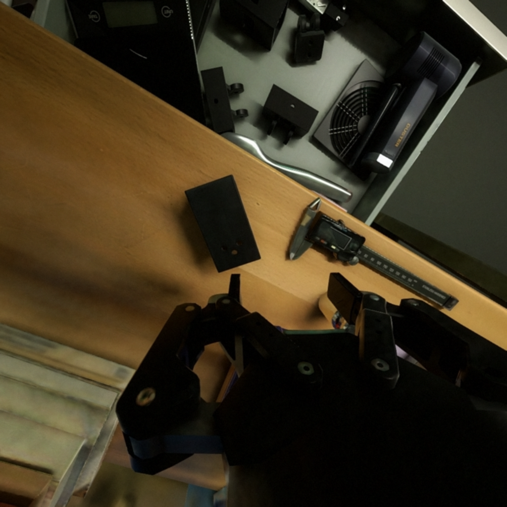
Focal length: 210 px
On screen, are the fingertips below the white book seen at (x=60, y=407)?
No.
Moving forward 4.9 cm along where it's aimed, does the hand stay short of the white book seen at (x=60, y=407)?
no
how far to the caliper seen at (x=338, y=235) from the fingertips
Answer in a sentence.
Right now, the caliper seen at (x=338, y=235) is 10.3 cm from the gripper tips.
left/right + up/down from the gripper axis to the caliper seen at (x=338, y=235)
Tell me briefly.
It's 7.4 cm to the right and 1.8 cm up.
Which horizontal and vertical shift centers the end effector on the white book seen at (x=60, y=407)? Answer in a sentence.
Pointing the fingers straight at the white book seen at (x=60, y=407) calls for a shift of 23.0 cm to the left and 15.5 cm down.
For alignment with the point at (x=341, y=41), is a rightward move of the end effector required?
yes
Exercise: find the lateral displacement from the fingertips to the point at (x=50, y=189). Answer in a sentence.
The sideways correction needed to align the end effector with the point at (x=50, y=189) is 22.8 cm to the left.
